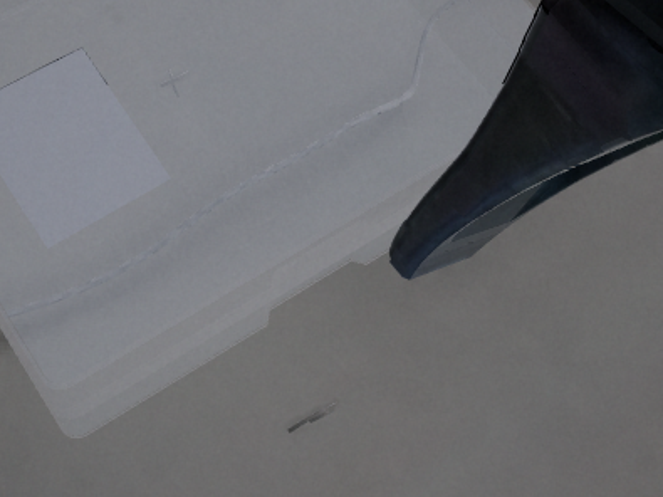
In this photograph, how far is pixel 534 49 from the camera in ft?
0.560

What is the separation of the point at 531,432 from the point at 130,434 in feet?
0.331

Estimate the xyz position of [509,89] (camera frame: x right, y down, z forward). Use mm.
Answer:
(27, -24, 180)

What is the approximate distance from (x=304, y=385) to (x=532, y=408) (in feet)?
0.193

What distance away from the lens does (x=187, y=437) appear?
11.46 inches

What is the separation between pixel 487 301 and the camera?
0.319m

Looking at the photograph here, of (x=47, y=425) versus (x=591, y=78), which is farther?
(x=47, y=425)

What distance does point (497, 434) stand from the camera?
0.303m

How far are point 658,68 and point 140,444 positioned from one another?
0.567ft

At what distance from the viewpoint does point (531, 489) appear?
0.977ft

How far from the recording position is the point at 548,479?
0.983 ft

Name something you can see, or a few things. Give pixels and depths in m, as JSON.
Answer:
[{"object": "clear case", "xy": [120, 24], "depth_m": 0.206}]

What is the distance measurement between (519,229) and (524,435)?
2.32 inches

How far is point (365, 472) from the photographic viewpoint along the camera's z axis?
0.294 meters

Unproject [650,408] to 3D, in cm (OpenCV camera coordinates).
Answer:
(8.2, 4.1, 31.2)

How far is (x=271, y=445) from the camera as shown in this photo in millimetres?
293

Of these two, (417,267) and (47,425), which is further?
(47,425)

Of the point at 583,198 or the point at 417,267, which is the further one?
the point at 583,198
